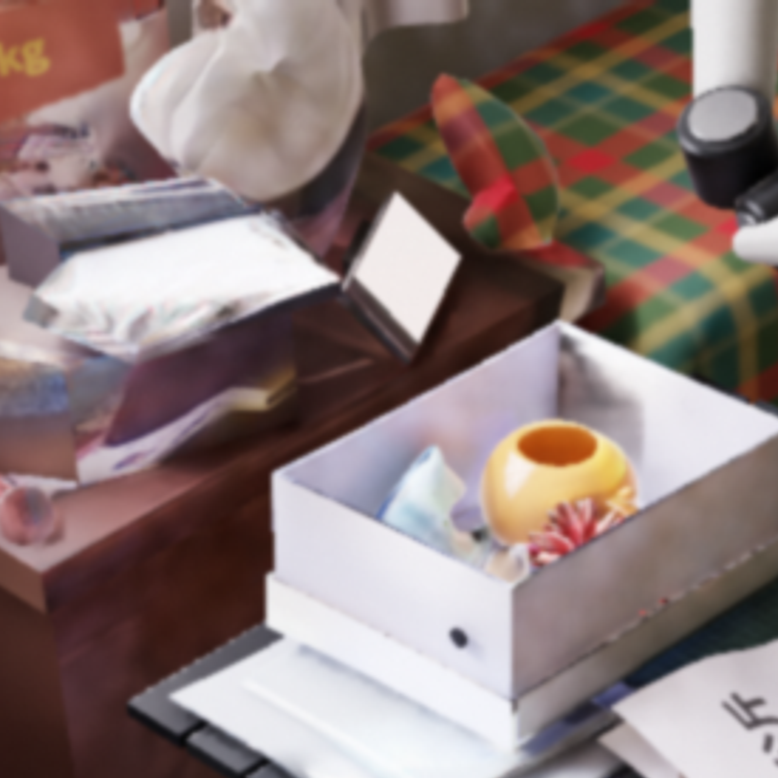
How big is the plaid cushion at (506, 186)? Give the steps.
True size ≈ 12.7 cm
Edges: (479, 88), (524, 248)
Apparent size = √((524 − 479)² + (248 − 88)²) = 166 px
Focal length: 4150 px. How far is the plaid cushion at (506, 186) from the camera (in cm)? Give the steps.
Distance = focal length × true size / apparent size = 4150 × 12.7 / 166 = 317.5 cm
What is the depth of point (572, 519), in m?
2.65
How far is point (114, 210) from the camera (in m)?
2.90
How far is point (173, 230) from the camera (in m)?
2.90
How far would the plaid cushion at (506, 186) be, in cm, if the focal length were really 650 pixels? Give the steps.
Distance = focal length × true size / apparent size = 650 × 12.7 / 166 = 49.7 cm
